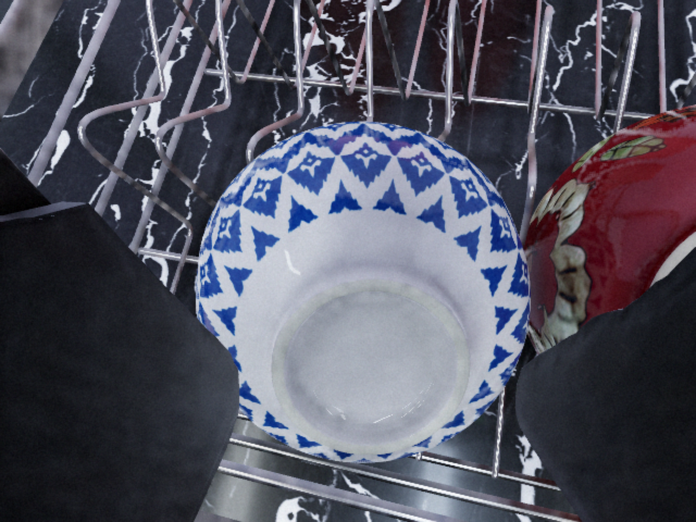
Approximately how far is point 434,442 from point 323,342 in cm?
5.1

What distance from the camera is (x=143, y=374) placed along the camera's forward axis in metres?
0.051

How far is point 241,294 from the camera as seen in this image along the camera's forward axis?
115 mm

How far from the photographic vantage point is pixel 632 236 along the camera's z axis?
4.31 inches

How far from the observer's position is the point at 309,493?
0.122 meters

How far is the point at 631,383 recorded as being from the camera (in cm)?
5.8

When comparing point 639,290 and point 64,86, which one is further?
point 64,86

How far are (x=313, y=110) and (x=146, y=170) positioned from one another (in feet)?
0.346

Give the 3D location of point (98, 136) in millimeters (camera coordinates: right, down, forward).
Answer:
(-154, -77, 272)

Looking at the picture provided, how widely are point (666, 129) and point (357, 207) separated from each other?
0.090 meters

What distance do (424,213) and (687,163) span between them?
65mm

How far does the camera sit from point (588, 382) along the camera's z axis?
0.222ft

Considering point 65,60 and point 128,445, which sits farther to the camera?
point 65,60

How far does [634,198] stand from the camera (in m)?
0.113

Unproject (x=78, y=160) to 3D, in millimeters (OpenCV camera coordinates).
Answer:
(-164, -61, 267)

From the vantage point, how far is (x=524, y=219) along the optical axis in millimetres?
137

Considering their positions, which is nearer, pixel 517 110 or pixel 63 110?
pixel 63 110

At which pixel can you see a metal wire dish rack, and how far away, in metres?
[141, 109], 0.205 metres
